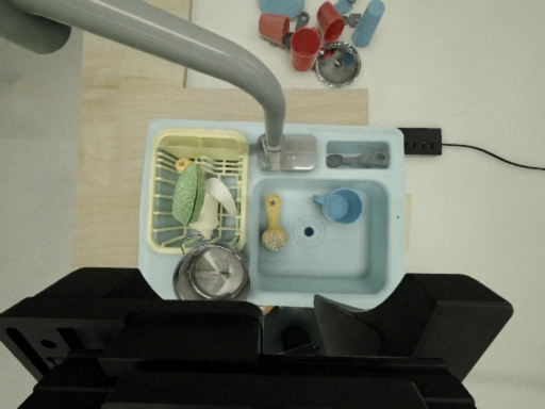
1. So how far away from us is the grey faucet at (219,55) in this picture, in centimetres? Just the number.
8.0
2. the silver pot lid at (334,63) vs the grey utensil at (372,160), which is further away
silver pot lid
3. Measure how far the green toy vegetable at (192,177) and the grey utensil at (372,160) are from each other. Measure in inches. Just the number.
10.7
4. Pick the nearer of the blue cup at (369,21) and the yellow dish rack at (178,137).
yellow dish rack
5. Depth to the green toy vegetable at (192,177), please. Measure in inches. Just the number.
9.2
